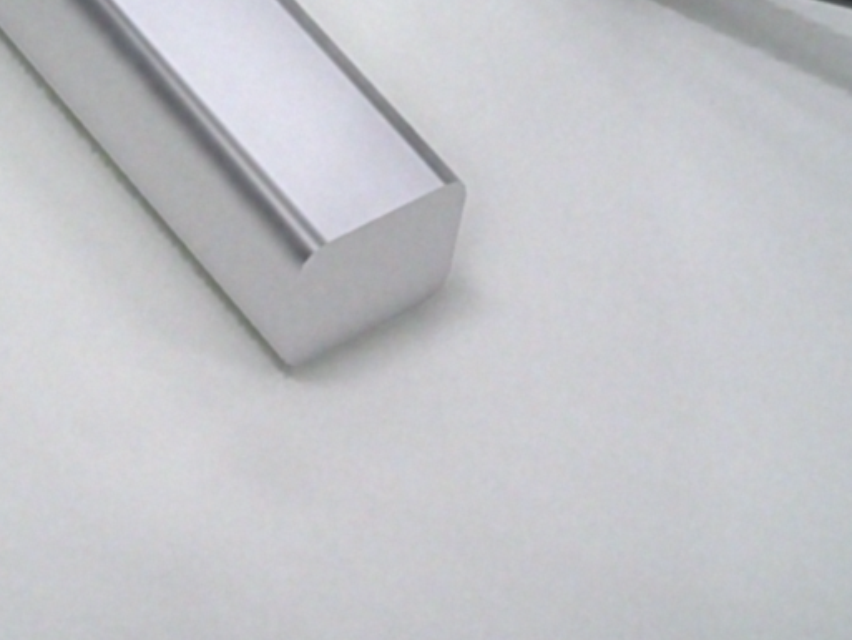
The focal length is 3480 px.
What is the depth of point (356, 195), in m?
0.392
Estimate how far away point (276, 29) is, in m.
0.407
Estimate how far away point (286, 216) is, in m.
0.390
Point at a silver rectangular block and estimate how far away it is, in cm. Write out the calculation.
Location: (195, 100)
Opposite edges: (114, 160), (298, 4)
Size in the image = √((298 − 114)² + (160 − 4)²) = 241 px
Actual size ≈ 2.9 cm
Depth = focal length × actual size ÷ size in the image = 3480 × 2.9 ÷ 241 = 41.9 cm
